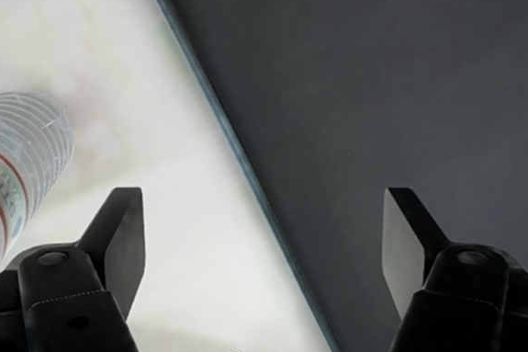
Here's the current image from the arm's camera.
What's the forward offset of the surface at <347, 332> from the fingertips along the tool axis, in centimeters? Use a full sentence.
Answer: The fingertips would draw level with the surface at <347, 332> after a forward move of 23.8 cm.
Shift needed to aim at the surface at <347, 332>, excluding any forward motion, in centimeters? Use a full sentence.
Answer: Depth aside, aligning with the surface at <347, 332> needs a move of 5.8 cm to the right and 18.0 cm down.
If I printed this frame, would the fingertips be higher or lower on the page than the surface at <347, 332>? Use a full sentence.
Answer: In the frame, the fingertips appear higher than the surface at <347, 332>.
